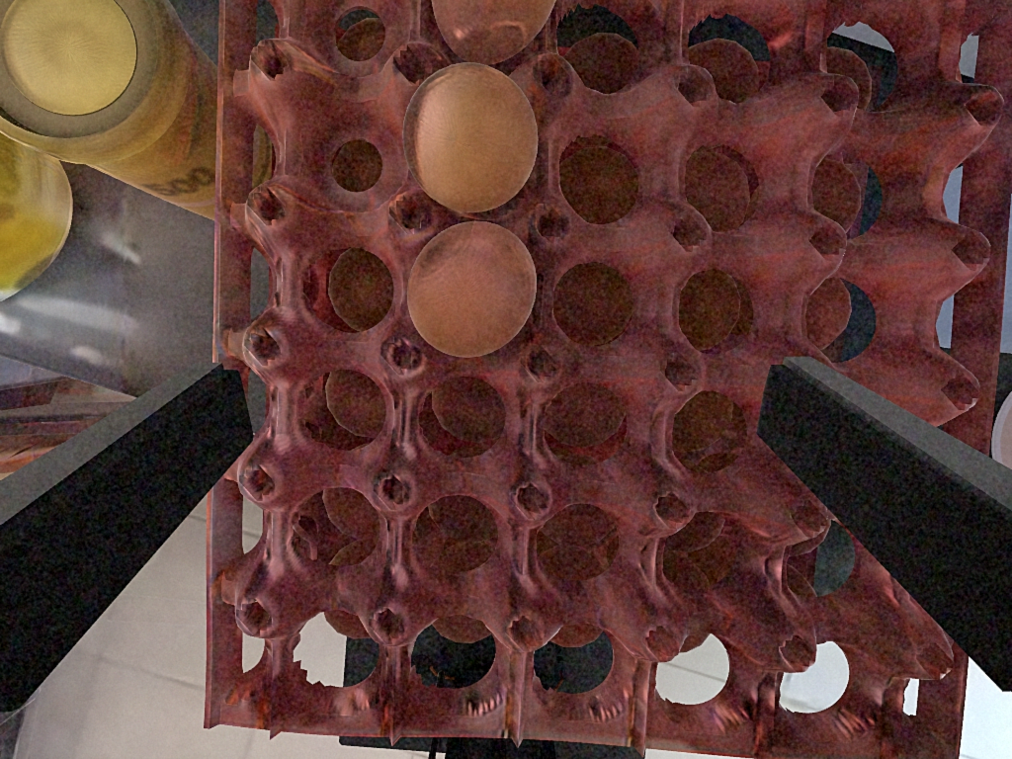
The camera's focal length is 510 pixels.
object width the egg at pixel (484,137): 42 mm
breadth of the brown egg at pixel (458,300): 41 mm
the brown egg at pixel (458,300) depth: 151 mm
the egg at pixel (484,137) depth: 149 mm
